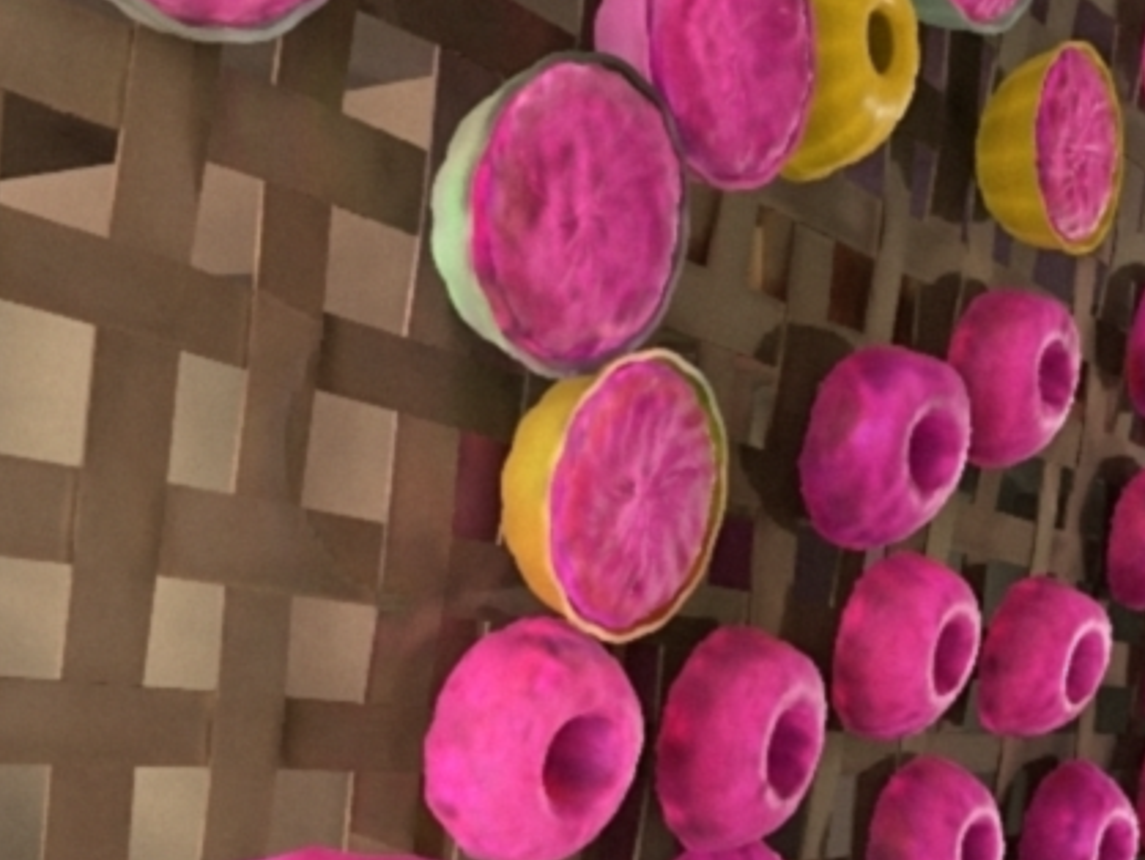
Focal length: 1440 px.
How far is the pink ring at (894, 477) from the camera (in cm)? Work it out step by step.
Real size: about 5.7 cm
Opposite edges: (858, 549), (910, 350)
Apparent size = sqrt((910 - 858)^2 + (549 - 350)^2) = 206 px
Distance from the camera = focal length * real size / apparent size = 1440 * 5.7 / 206 = 39.8 cm
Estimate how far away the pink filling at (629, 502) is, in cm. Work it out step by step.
Real size: about 5.8 cm
Opposite edges: (606, 626), (655, 364)
Apparent size = sqrt((655 - 606)^2 + (626 - 364)^2) = 267 px
Distance from the camera = focal length * real size / apparent size = 1440 * 5.8 / 267 = 31.3 cm
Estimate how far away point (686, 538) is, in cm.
33.2
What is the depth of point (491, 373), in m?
0.325
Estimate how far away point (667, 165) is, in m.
0.308
